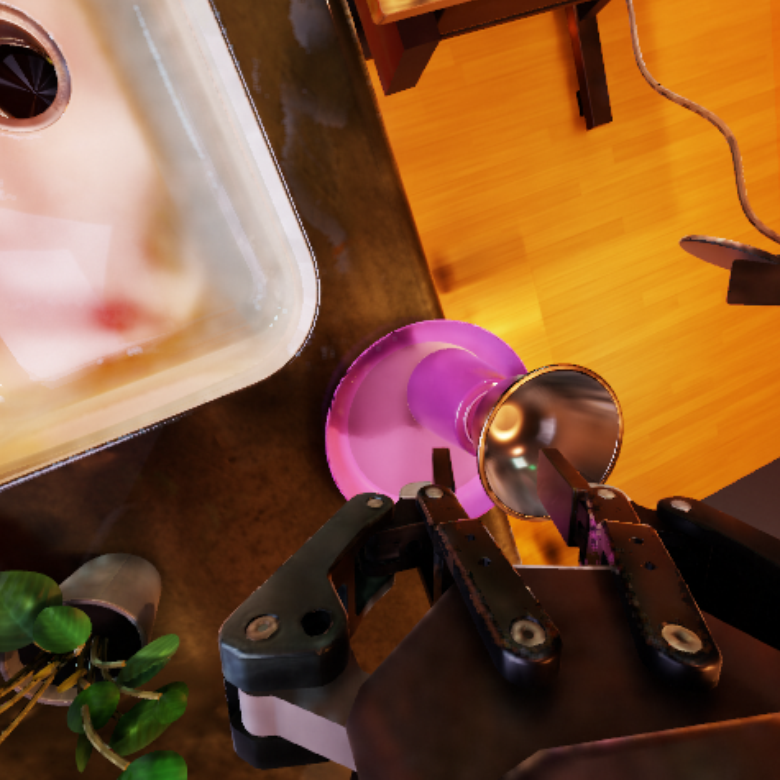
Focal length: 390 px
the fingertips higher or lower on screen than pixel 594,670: higher
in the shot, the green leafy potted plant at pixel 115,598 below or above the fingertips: below
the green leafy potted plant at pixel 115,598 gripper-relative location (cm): left 23.1, down 12.3, forward 6.0
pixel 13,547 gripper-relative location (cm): left 32.9, down 10.9, forward 9.2
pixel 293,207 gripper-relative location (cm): left 12.5, up 13.6, forward 15.5
